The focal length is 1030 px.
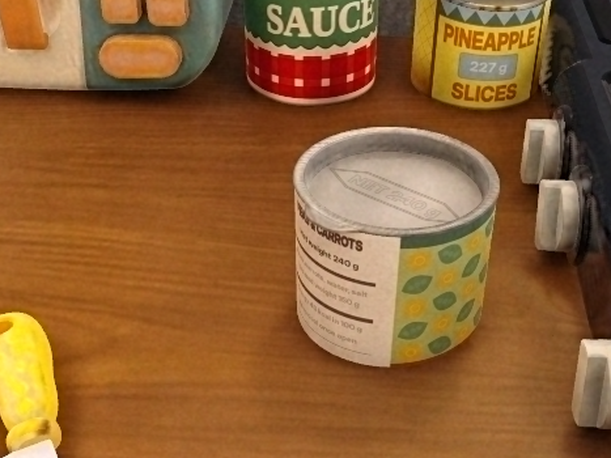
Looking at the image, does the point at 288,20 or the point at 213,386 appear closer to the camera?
the point at 213,386

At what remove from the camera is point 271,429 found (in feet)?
1.046

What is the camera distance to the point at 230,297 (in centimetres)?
37.3

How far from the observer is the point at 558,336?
35.6 cm

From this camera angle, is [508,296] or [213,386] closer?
[213,386]

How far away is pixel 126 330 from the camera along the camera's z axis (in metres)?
0.358

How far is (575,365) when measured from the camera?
343 millimetres

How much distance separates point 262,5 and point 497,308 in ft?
0.623

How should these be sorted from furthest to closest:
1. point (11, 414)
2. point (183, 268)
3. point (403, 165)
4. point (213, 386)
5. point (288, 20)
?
point (288, 20)
point (183, 268)
point (403, 165)
point (213, 386)
point (11, 414)

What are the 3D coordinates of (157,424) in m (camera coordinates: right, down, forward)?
(-0.046, 0.061, 0.321)

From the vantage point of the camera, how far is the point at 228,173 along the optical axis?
1.457ft

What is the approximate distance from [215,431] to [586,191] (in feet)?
0.524

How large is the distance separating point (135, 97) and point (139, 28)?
42mm

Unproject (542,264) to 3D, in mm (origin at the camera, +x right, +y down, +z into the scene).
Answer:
(91, 14, 390)

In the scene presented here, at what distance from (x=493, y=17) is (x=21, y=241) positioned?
228 mm

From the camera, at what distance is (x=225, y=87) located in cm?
51.1

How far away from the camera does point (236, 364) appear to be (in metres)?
0.344
